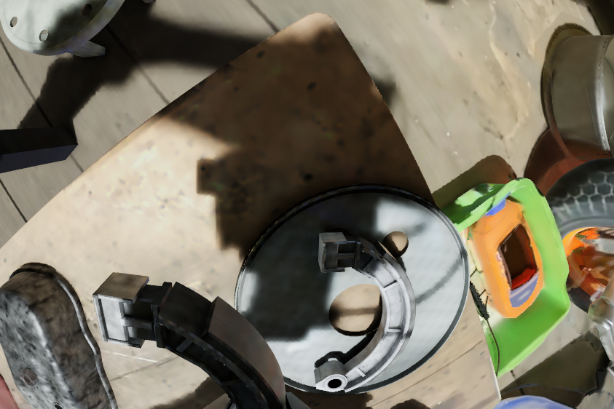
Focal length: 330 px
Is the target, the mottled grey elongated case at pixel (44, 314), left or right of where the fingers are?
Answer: left
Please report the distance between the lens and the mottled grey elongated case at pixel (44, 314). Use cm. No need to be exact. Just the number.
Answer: 20
